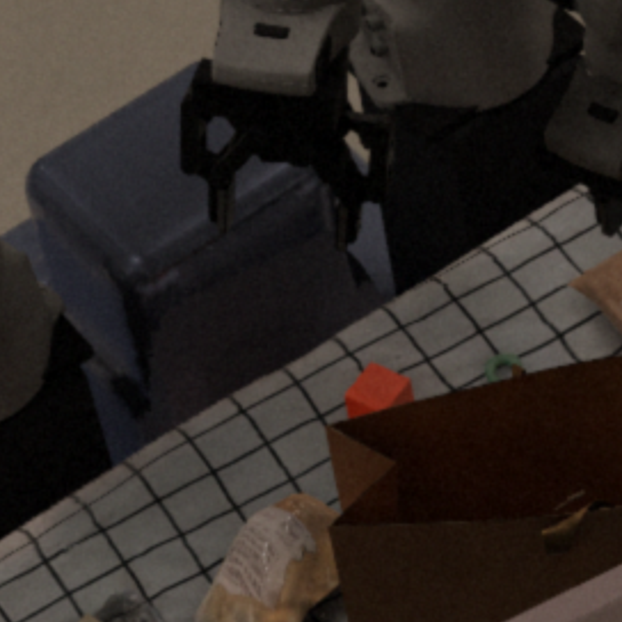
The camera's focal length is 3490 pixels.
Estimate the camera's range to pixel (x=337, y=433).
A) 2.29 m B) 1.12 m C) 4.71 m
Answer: A
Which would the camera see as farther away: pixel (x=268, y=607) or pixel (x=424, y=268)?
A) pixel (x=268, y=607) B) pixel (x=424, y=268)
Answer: B
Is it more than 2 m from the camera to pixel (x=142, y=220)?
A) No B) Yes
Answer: B
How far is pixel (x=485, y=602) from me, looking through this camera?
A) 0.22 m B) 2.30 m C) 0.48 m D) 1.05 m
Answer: B
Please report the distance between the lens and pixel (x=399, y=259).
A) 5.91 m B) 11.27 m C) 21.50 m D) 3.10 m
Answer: D
